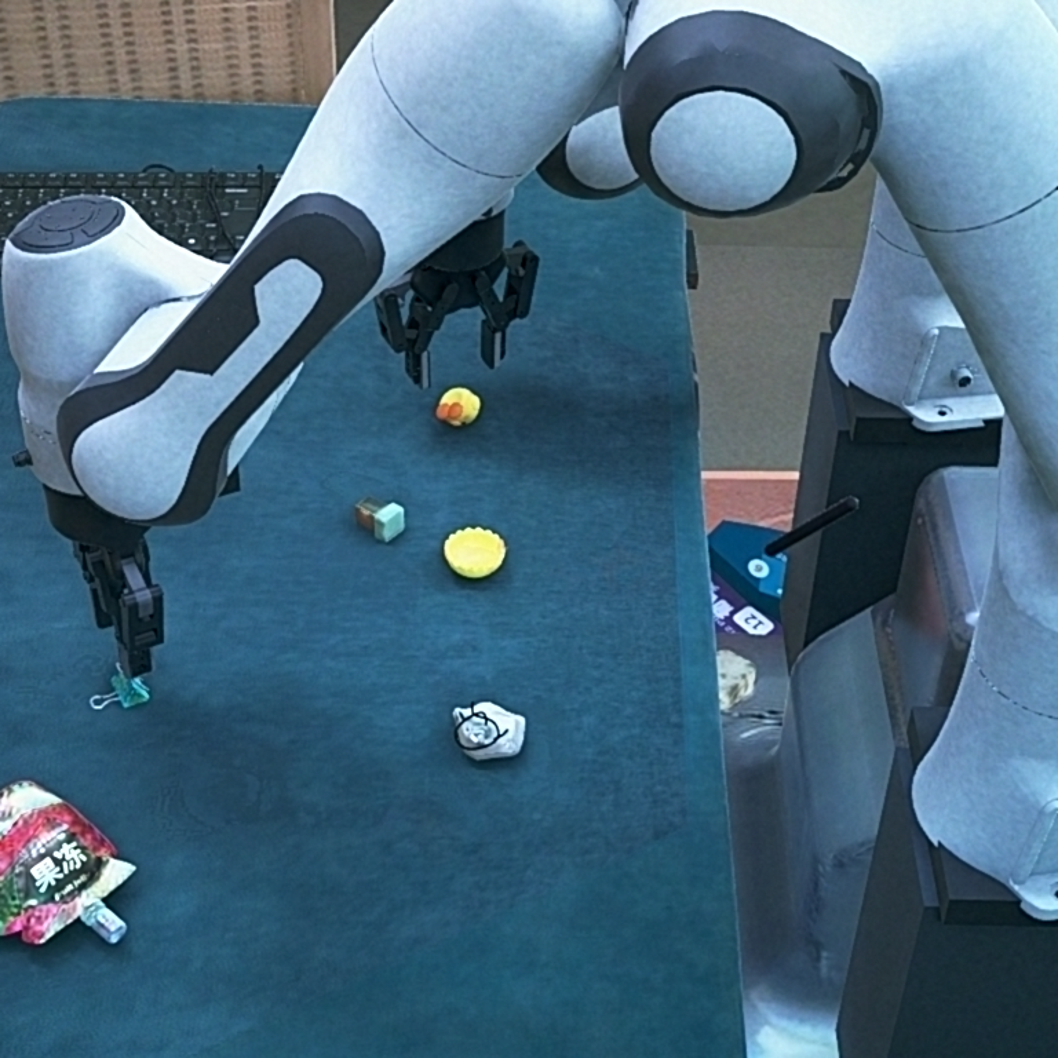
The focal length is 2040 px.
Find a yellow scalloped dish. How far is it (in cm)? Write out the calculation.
Position in the image: (478, 559)
Edges: (445, 552), (503, 552)
Apparent span = 503 - 445 = 58 px
Real span ≈ 4.4 cm
Depth = focal length × real span / apparent span = 2040 × 4.4 / 58 = 154.8 cm
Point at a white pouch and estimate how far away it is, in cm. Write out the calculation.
Position in the image: (488, 730)
Edges: (454, 730), (524, 730)
Apparent span = 524 - 454 = 70 px
Real span ≈ 4.8 cm
Depth = focal length × real span / apparent span = 2040 × 4.8 / 70 = 139.9 cm
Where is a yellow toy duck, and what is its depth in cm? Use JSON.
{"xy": [459, 412], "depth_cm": 166.6}
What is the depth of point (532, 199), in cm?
195.8
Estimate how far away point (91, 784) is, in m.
1.379
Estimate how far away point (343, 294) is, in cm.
104.8
